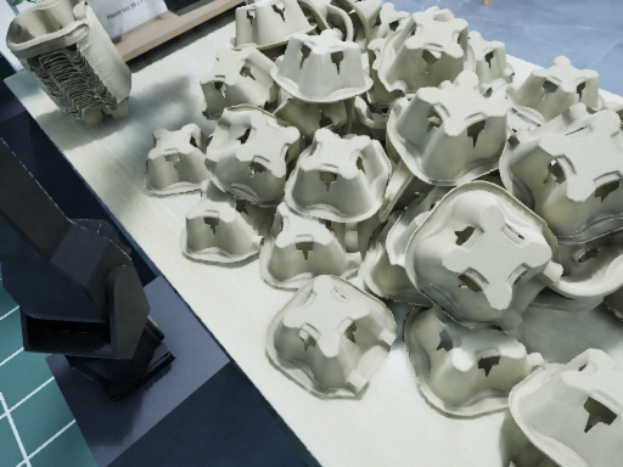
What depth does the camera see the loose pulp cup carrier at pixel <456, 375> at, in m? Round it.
approx. 0.34m
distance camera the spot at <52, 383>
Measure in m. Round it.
approx. 0.76m
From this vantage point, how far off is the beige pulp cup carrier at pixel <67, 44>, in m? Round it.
approx. 0.54m
